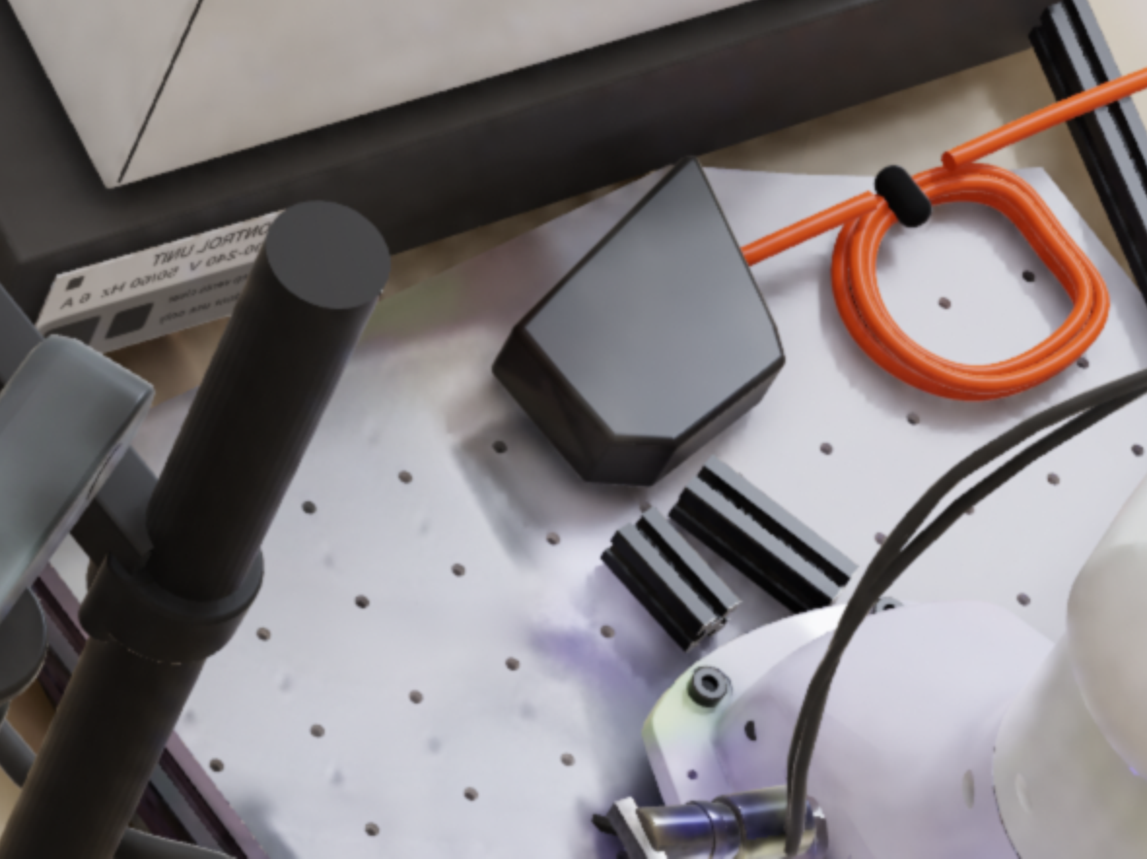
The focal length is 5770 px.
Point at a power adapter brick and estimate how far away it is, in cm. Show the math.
Position in the image: (689, 360)
Edges: (585, 255), (729, 425)
Size in the image = sqrt((729 - 585)**2 + (425 - 255)**2) = 223 px
Actual size ~ 8.0 cm
Depth = focal length * actual size / size in the image = 5770 * 8.0 / 223 = 207.0 cm
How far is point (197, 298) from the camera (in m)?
2.046
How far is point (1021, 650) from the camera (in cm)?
193.0
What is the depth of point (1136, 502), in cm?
165.1
